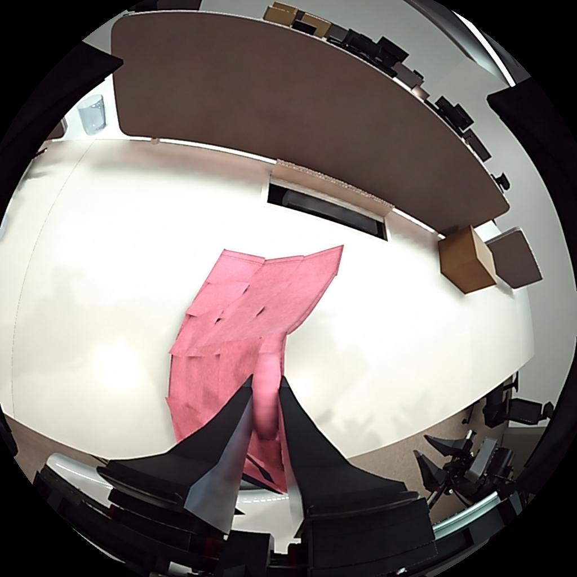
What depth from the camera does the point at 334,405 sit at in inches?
16.00

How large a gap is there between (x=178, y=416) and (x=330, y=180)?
0.581 m

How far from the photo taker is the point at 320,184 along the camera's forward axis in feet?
1.712

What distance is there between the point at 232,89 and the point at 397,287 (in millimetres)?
618

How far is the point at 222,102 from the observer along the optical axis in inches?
12.83

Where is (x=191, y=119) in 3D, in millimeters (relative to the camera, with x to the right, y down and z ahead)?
(-212, -370, 357)

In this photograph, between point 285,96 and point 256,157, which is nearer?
point 285,96

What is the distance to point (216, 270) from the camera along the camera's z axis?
37.9 cm

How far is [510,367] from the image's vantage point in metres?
0.926

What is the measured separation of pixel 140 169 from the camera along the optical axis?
0.375 metres

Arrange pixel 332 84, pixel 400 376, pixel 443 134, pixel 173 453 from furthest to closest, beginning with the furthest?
1. pixel 400 376
2. pixel 443 134
3. pixel 332 84
4. pixel 173 453

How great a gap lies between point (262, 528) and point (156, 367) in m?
0.408

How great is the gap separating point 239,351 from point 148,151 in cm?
54.3

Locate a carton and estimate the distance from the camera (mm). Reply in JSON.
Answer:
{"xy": [462, 271], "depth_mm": 627}

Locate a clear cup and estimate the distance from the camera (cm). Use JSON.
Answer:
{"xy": [93, 130], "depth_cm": 31.8}

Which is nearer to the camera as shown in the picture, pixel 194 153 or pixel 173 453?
pixel 173 453

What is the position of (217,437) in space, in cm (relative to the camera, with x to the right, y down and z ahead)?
(-2.3, 4.9, 5.9)

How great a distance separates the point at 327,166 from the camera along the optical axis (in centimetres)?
50.3

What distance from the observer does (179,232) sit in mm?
381
